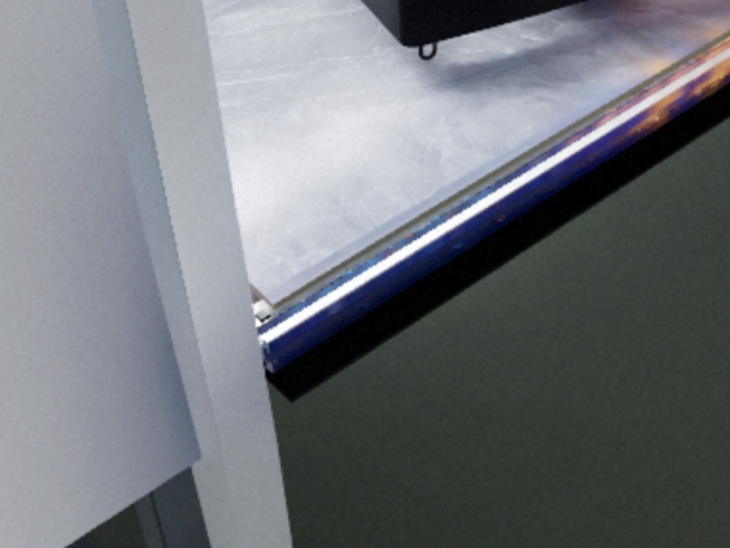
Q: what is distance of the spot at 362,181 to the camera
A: ~91.5 centimetres.
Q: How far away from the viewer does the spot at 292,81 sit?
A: ~102.5 centimetres.
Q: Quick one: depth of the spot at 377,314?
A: ~91.0 centimetres.
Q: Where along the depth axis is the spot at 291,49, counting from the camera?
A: ~106.7 centimetres.
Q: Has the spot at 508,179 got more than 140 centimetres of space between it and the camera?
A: Nope.
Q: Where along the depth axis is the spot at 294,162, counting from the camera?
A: ~93.6 centimetres.
